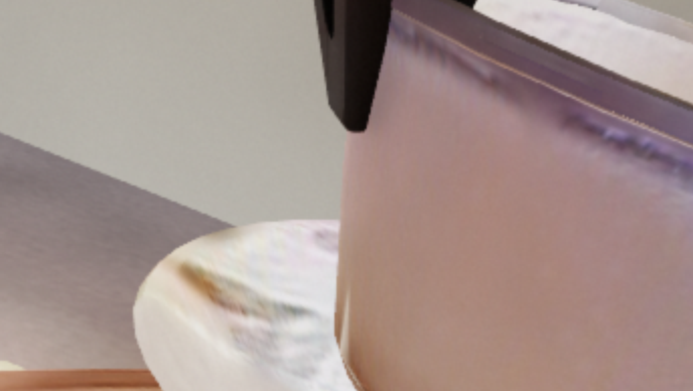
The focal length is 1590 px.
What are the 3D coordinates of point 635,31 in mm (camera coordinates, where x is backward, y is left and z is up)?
(-342, -62, 35)

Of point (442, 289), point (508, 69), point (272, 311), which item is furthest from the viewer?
point (272, 311)

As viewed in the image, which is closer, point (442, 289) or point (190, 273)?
point (442, 289)

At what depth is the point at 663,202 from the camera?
0.229 m

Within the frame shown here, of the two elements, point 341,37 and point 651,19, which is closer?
point 341,37

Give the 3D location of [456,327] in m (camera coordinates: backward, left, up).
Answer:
(-0.253, -0.017, -0.021)

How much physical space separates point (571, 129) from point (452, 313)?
3.9cm

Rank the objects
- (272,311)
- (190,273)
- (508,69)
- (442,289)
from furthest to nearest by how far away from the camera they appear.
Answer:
1. (272,311)
2. (190,273)
3. (442,289)
4. (508,69)

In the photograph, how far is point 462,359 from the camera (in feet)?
0.832

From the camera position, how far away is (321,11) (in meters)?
0.268

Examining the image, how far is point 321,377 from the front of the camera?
1.097ft

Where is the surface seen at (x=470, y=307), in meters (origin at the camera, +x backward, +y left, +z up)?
(-0.249, -0.019, -0.018)

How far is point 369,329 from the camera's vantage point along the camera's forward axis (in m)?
0.271

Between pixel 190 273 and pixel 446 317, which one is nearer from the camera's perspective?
pixel 446 317

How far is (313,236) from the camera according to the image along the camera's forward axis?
0.355 metres

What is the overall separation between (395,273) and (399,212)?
11 mm

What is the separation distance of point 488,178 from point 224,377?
0.086 meters

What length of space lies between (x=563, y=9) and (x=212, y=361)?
0.106 meters

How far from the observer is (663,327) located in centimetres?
23.7

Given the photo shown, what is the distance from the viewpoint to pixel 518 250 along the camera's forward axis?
241 millimetres

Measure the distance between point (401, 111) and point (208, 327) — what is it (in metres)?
0.077

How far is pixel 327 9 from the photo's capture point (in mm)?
266
